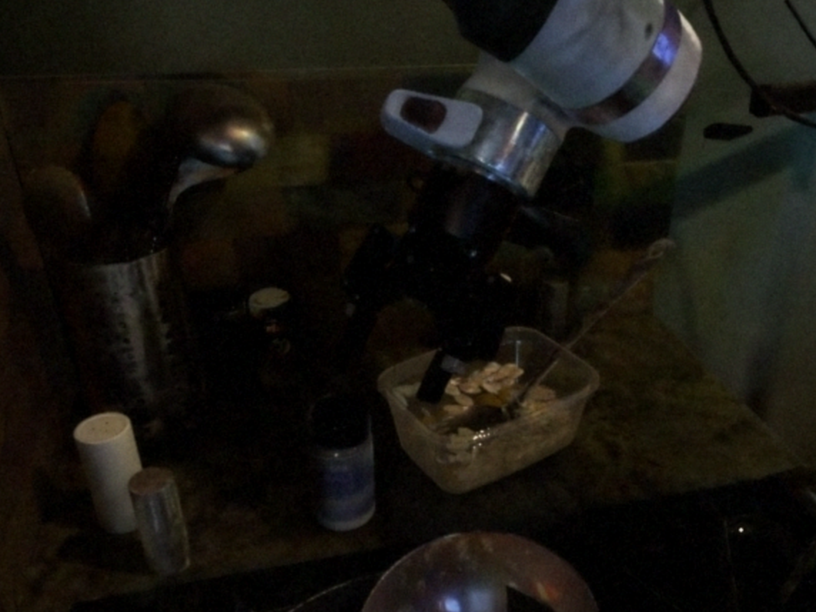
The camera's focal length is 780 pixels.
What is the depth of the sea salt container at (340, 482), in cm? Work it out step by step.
Physical span ≈ 4.6 cm
Edge pixels: (312, 485), (373, 480)
Span in pixels = √((373 − 312)² + (485 − 480)²) = 61 px
Depth = focal length × physical span ÷ span in pixels = 780 × 4.6 ÷ 61 = 58.8 cm
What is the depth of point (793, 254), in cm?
97.4
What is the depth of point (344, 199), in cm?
75.4
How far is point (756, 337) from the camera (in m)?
1.024
